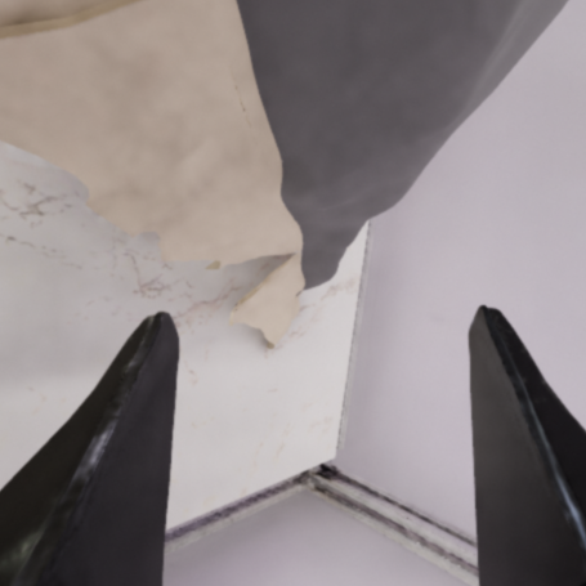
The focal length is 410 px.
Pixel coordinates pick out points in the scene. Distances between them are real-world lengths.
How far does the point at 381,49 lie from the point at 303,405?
37.2 cm

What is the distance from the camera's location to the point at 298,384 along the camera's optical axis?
399 mm

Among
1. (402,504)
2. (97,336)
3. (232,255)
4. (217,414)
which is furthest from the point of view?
(402,504)

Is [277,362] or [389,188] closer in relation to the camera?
[389,188]

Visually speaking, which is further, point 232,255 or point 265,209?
point 232,255

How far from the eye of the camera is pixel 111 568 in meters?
0.09

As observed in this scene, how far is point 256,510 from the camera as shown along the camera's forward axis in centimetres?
43.7

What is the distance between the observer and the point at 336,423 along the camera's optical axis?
45.5 centimetres

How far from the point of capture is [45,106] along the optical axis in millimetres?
65

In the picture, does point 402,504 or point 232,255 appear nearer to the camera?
point 232,255

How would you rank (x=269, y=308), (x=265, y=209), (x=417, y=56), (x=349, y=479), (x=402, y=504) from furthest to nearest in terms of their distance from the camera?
(x=349, y=479)
(x=402, y=504)
(x=269, y=308)
(x=265, y=209)
(x=417, y=56)

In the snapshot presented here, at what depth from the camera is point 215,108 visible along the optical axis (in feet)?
0.25

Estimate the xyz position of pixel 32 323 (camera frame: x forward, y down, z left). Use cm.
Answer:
(23.4, 1.6, 13.6)

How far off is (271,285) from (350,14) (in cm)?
20.6

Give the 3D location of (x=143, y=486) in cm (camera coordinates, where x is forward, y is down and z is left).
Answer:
(10.6, 4.7, 3.6)

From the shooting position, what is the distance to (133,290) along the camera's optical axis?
270 mm

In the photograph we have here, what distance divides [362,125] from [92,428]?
0.09 meters

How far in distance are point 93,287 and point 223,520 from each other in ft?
0.89

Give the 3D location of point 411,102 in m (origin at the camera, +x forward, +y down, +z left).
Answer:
(0.091, -0.043, -0.027)

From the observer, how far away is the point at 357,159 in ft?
0.38

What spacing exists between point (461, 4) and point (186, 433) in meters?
0.31

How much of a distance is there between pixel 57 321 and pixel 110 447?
177 mm

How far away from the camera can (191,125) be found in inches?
3.00
